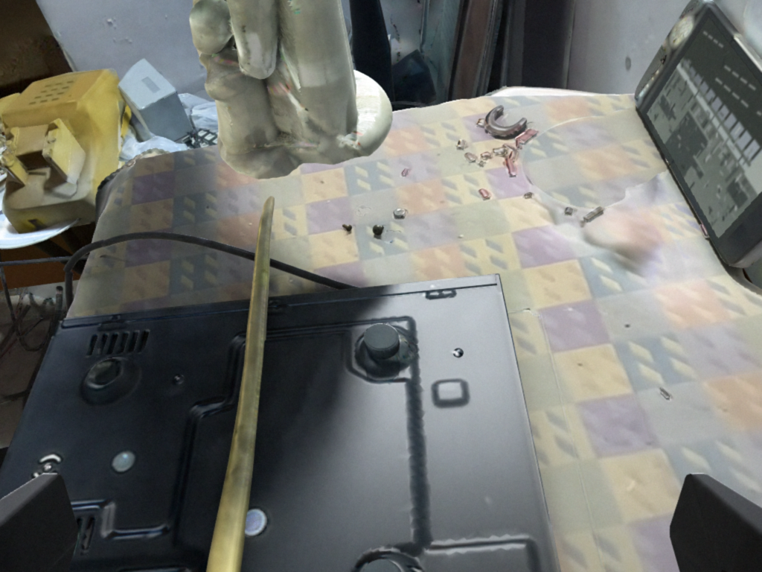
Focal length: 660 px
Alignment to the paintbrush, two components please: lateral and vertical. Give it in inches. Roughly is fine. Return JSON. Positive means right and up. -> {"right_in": -2, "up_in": -4}
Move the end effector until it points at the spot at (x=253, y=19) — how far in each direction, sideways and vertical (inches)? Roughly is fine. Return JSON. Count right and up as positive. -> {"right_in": -2, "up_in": 2}
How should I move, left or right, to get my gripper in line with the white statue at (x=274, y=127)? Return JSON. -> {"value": "left"}
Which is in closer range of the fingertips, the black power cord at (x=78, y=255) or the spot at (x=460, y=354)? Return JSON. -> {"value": "spot at (x=460, y=354)"}
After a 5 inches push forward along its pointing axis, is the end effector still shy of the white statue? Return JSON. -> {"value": true}
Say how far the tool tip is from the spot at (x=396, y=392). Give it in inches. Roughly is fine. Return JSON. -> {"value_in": 6}
